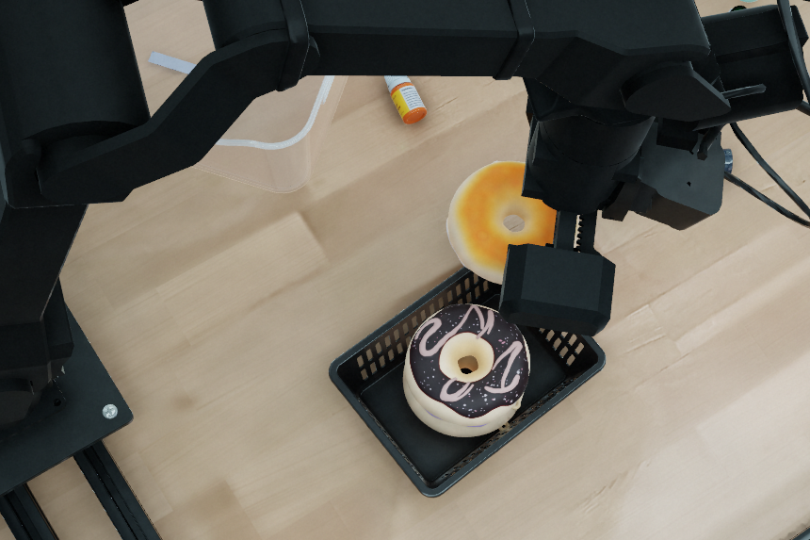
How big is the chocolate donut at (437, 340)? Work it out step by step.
True size: about 8.1 cm
Edge pixels: (405, 365), (530, 365)
Size in pixels = 530 - 405 = 125 px
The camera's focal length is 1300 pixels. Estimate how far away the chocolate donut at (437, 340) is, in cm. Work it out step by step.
Distance from the camera = focal length * true size / size in pixels = 1300 * 8.1 / 125 = 84.2 cm
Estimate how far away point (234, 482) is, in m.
0.859
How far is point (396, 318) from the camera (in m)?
0.852
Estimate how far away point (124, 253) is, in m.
0.893
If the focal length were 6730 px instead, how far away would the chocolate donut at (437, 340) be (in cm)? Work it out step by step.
Distance from the camera = focal length * true size / size in pixels = 6730 * 8.1 / 125 = 436.1 cm
